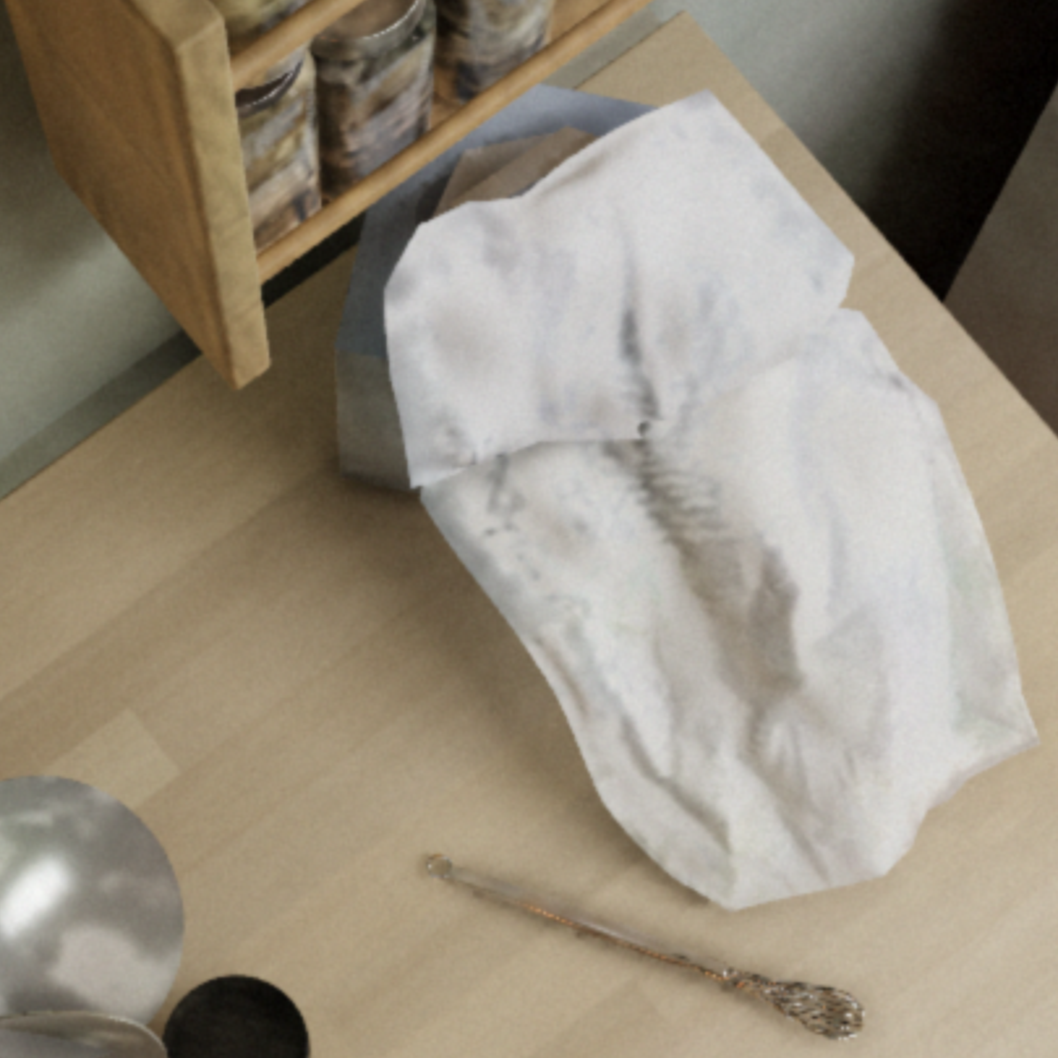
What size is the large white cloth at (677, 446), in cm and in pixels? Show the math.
Physical span ≈ 29.0 cm
Edges: (492, 144), (915, 835)
Span in pixels = √((915 - 492)² + (835 - 144)²) = 810 px
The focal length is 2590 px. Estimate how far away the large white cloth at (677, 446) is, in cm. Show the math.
Distance = focal length · physical span / span in pixels = 2590 · 29.0 / 810 = 92.7 cm
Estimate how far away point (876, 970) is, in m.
0.981
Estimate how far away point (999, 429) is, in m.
1.024
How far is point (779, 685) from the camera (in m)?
0.912
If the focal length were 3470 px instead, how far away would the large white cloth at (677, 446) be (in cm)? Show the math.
Distance = focal length · physical span / span in pixels = 3470 · 29.0 / 810 = 124.2 cm
